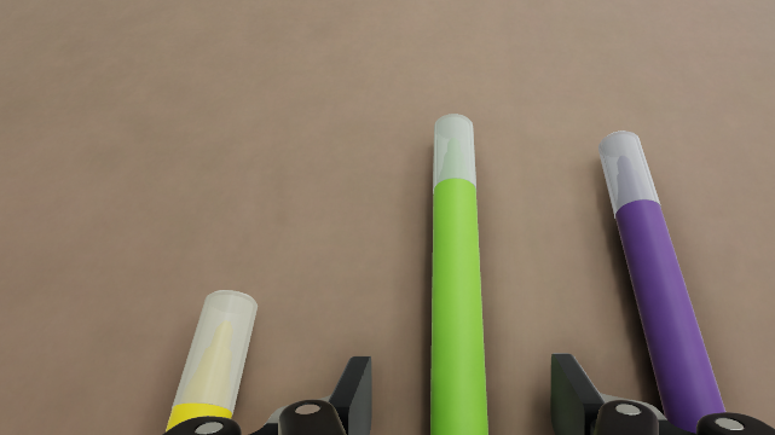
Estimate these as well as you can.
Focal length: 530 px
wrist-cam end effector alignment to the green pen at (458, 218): Left by 0 mm, up by 47 mm.
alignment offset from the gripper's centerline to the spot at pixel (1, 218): Left by 175 mm, up by 45 mm.
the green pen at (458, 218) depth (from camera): 184 mm.
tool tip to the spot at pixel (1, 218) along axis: 46 mm.
